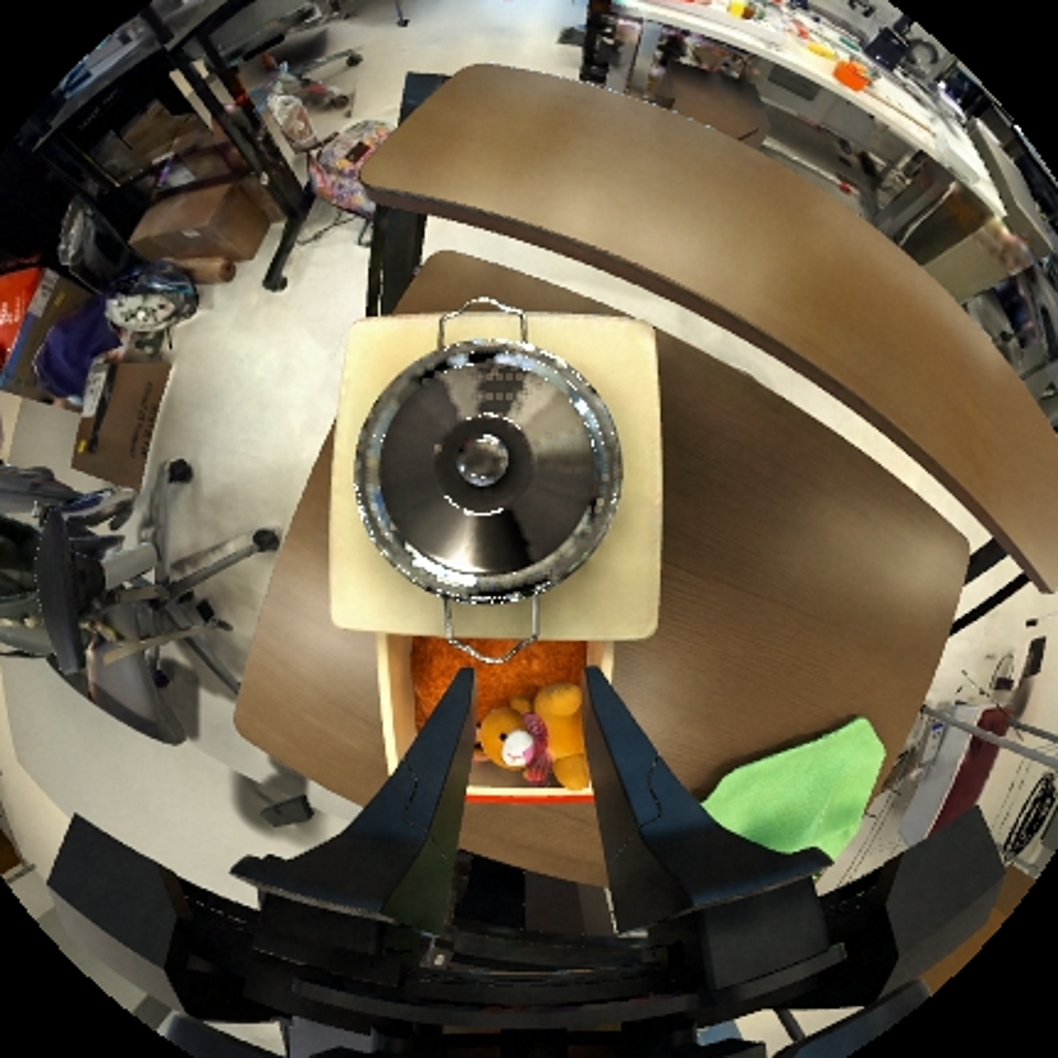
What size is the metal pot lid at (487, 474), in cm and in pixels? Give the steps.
Actual size ≈ 9.8 cm
Edges: (487, 338), (487, 601)
Size in the image = 601 - 338 = 263 px
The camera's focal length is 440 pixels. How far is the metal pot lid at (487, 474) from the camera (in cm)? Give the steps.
Distance from the camera = focal length × actual size / size in the image = 440 × 9.8 / 263 = 16.4 cm
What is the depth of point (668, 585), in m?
0.295
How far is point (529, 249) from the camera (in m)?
1.043
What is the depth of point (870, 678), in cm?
29.1
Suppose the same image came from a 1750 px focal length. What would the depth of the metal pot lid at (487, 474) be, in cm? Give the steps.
Distance from the camera = focal length × actual size / size in the image = 1750 × 9.8 / 263 = 65.2 cm
